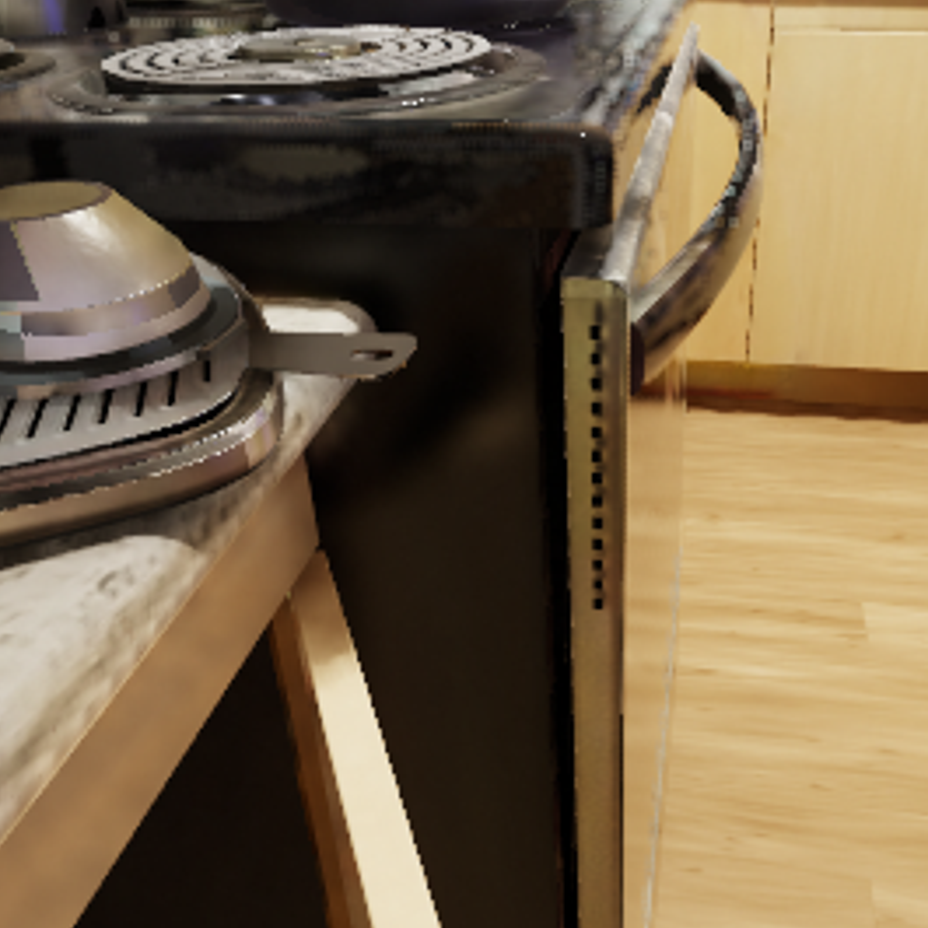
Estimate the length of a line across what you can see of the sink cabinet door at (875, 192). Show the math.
Physical size ≈ 61.6 cm
Edges: (862, 367), (888, 31)
Size in pixels = sqrt((888 - 862)^2 + (367 - 31)^2) = 337 px
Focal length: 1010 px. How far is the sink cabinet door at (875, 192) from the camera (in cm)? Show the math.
Depth = focal length * physical size / size in pixels = 1010 * 61.6 / 337 = 184.6 cm
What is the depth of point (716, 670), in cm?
143.8
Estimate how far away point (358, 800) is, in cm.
31.2
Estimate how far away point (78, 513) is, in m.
0.234
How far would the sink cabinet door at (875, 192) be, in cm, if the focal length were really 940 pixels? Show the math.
Depth = focal length * physical size / size in pixels = 940 * 61.6 / 337 = 171.8 cm
